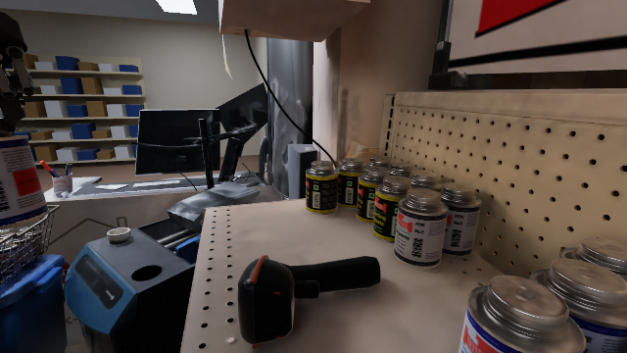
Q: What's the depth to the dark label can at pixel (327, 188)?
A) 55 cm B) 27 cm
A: A
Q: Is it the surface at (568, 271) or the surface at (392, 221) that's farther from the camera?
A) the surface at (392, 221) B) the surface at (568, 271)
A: A
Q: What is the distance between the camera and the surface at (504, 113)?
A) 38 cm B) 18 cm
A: A
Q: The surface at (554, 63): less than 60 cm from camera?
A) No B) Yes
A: B
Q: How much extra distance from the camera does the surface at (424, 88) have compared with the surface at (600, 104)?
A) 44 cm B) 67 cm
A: A
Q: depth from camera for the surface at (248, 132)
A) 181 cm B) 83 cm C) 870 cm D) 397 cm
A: A
